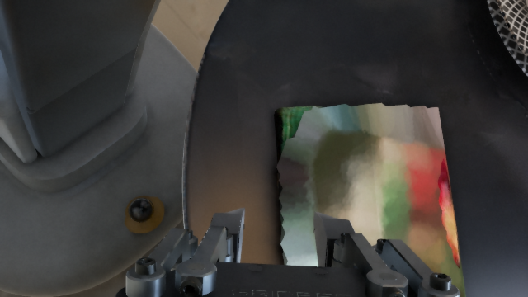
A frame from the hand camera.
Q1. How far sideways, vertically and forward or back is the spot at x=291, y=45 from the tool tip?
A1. 1.5 cm to the right, 9.8 cm up, 16.8 cm forward.

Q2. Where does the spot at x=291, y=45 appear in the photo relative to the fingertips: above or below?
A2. Above.

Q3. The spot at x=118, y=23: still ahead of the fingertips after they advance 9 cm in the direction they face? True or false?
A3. True.

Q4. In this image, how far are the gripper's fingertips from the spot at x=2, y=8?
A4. 21.4 cm.

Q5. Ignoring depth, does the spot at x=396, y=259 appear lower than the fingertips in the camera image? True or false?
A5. True.

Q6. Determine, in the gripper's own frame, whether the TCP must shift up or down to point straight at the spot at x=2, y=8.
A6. Up.

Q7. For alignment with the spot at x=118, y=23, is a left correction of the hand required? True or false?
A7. True.

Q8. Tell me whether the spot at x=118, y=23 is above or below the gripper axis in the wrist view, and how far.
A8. 12.2 cm up.

